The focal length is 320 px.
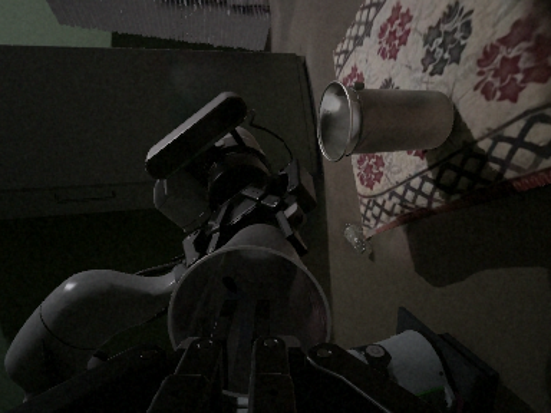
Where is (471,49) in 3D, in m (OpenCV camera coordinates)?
(0.271, -0.218, 0.445)

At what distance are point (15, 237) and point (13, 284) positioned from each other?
22.9cm

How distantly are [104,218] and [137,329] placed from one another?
0.587 metres

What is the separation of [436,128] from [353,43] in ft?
1.260

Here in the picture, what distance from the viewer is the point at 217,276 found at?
0.216 meters

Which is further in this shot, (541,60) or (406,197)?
(406,197)

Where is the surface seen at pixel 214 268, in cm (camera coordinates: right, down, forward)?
(-4.1, 4.1, 20.8)

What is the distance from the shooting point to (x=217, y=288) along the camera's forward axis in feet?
0.693

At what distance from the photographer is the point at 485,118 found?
43.1 centimetres

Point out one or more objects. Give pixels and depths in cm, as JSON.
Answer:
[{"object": "large steel tumbler", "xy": [342, 109], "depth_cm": 52.0}, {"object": "metal container", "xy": [411, 125], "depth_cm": 46.1}]

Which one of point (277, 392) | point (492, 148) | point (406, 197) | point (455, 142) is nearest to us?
point (277, 392)

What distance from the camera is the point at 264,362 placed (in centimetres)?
10.1

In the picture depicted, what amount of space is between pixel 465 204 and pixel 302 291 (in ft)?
1.339

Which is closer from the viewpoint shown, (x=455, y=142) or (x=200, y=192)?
(x=200, y=192)

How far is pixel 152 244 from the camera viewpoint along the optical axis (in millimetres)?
1644

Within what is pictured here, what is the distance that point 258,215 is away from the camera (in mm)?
283

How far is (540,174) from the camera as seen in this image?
14.61 inches

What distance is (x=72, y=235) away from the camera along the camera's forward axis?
157.6 centimetres
